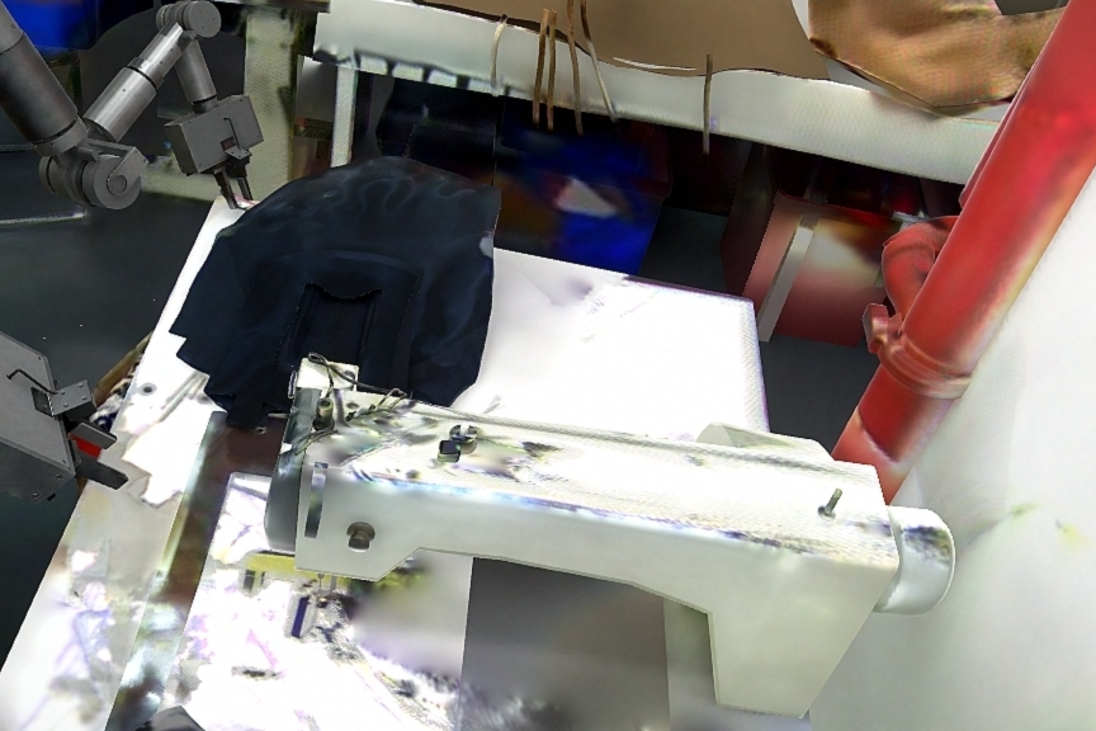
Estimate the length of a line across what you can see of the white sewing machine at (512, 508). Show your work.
Real size ≈ 72.7 cm
Edges: (280, 451), (925, 612)
Apparent size = √((925 − 280)² + (612 − 451)²) = 665 px
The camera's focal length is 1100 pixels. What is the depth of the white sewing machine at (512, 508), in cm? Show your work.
Depth = focal length × real size ÷ apparent size = 1100 × 72.7 ÷ 665 = 120.3 cm
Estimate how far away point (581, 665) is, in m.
1.373
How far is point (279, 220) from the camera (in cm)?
176.8
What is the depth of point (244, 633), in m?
1.308
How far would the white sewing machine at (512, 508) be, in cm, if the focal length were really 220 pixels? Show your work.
Depth = focal length × real size ÷ apparent size = 220 × 72.7 ÷ 665 = 24.1 cm
